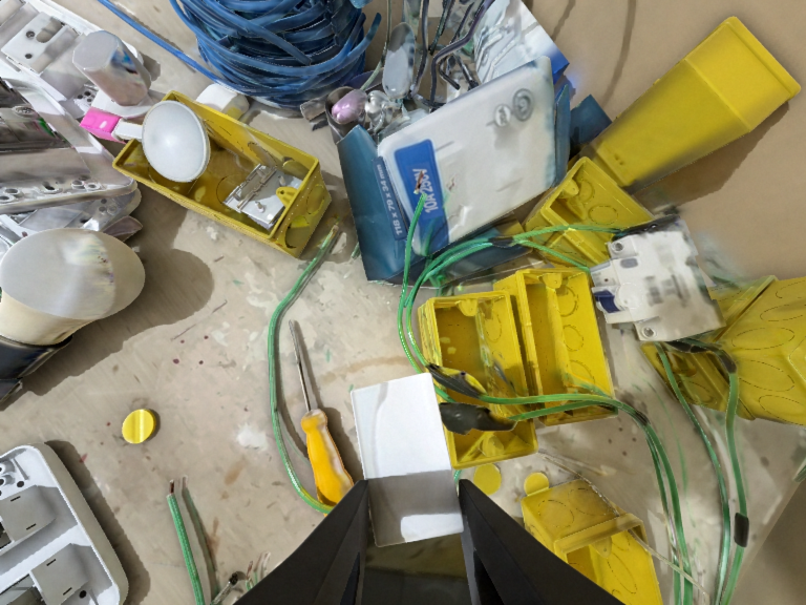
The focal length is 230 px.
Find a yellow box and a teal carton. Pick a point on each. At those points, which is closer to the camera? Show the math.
Yellow box: at (738, 74), depth ≈ 13.5 cm
Teal carton: at (364, 199), depth ≈ 16.4 cm
Compare the depths: 13.5 < 16.4
Answer: yellow box
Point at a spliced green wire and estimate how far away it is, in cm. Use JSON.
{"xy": [475, 419], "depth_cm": 12.8}
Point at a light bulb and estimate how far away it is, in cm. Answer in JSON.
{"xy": [60, 296], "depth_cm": 12.8}
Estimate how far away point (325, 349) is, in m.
0.18
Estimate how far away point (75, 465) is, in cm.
15.4
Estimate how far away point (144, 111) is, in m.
0.16
